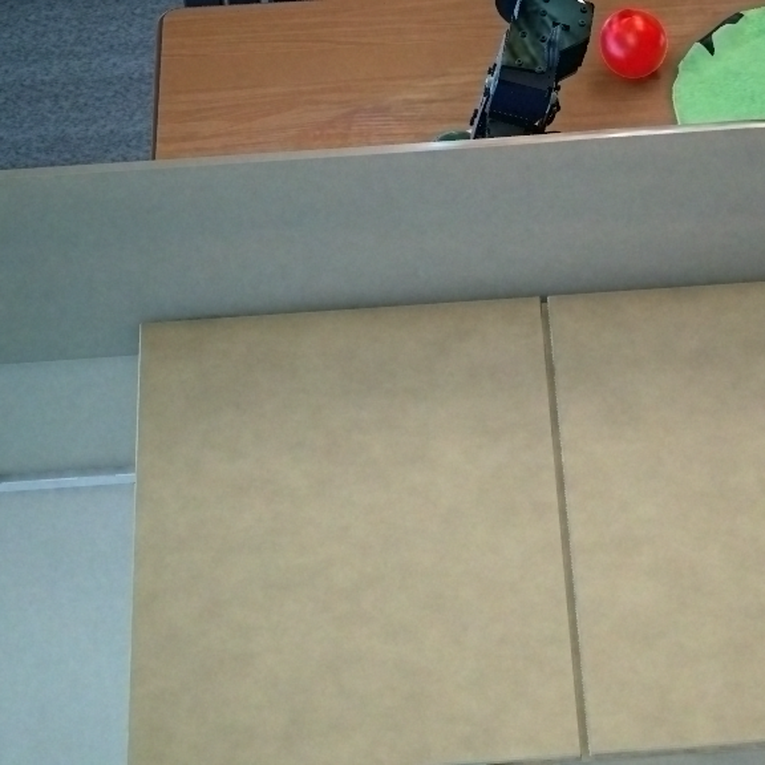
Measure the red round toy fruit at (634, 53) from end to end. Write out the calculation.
Real size ~ 4.6 cm
Edges: (634, 9), (634, 78)
Size in the image = 78 - 9 = 69 px
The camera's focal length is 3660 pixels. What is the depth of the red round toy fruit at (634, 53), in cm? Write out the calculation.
Depth = focal length * real size / size in the image = 3660 * 4.6 / 69 = 244.0 cm
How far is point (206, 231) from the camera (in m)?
2.20
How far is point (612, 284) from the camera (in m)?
2.27
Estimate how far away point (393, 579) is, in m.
2.10
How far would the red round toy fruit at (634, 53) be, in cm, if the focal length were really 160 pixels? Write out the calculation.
Depth = focal length * real size / size in the image = 160 * 4.6 / 69 = 10.7 cm
